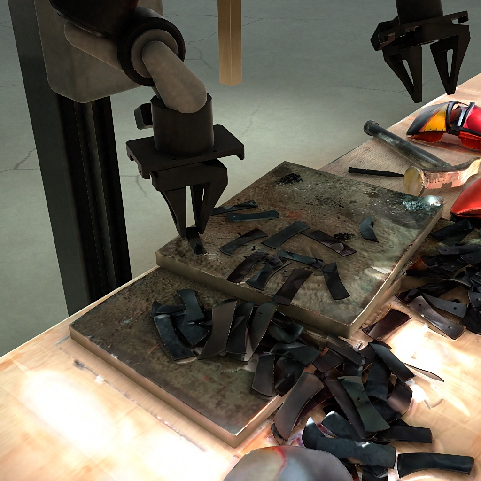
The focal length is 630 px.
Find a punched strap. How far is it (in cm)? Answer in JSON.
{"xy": [448, 330], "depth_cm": 61.4}
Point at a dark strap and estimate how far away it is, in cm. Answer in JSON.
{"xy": [370, 418], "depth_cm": 50.4}
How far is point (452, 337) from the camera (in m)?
0.607
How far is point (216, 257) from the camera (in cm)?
66.9
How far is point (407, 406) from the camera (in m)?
0.530
